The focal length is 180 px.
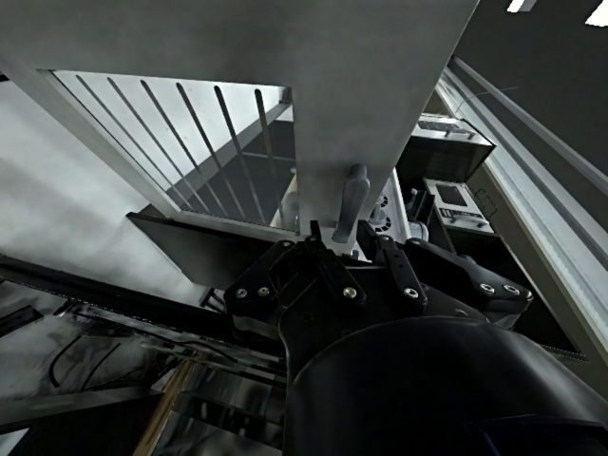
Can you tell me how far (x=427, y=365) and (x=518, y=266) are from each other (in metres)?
0.69

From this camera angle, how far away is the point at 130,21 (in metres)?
0.10

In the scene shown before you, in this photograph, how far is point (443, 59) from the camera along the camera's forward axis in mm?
84

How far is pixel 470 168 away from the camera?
2.227 feet

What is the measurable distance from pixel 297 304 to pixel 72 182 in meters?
0.39

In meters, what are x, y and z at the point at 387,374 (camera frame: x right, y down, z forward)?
(0.015, 0.027, 0.032)

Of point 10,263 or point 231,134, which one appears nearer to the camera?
point 231,134

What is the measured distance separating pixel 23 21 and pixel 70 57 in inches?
0.87

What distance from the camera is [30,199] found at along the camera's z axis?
22.4 cm

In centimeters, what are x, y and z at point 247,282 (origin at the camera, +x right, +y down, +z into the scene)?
(-2.7, 2.7, 8.6)

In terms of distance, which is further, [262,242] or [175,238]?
[175,238]

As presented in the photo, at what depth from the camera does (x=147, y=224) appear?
13.22 inches

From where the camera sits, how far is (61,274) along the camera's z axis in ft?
0.61

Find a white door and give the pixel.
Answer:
(430, 126)

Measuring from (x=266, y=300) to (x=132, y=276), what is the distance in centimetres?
44.9

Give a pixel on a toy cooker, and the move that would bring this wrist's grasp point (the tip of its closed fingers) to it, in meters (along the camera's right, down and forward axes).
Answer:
(429, 201), offset (0.291, -0.068, 0.281)

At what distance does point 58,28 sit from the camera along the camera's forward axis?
0.11 metres

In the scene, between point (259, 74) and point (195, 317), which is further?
point (195, 317)

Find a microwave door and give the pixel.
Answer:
[462, 211]

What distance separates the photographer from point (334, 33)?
3.35 inches
